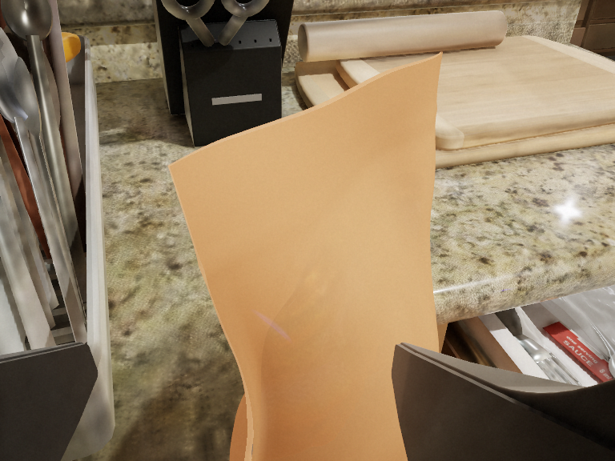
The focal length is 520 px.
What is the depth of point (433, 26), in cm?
68.0
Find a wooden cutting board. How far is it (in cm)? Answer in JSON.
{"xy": [582, 139], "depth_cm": 54.1}
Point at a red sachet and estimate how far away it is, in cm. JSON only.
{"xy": [585, 350], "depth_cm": 47.5}
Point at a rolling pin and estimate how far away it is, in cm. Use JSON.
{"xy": [317, 42], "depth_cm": 64.2}
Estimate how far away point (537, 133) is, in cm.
52.9
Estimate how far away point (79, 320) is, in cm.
26.0
